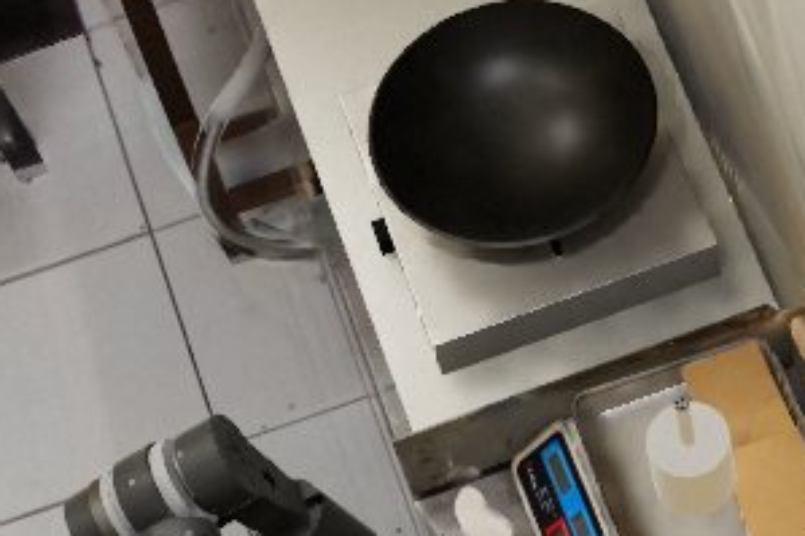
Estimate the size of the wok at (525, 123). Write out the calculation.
Physical size ≈ 36.1 cm
Edges: (369, 123), (656, 123)
Size in the image = 656 − 369 = 287 px
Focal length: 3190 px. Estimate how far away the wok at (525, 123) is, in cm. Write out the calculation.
Depth = focal length × physical size ÷ size in the image = 3190 × 36.1 ÷ 287 = 401.3 cm
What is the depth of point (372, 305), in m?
4.097
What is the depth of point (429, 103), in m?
4.051
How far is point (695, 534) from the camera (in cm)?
369.3
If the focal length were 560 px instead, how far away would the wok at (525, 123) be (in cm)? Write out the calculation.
Depth = focal length × physical size ÷ size in the image = 560 × 36.1 ÷ 287 = 70.4 cm
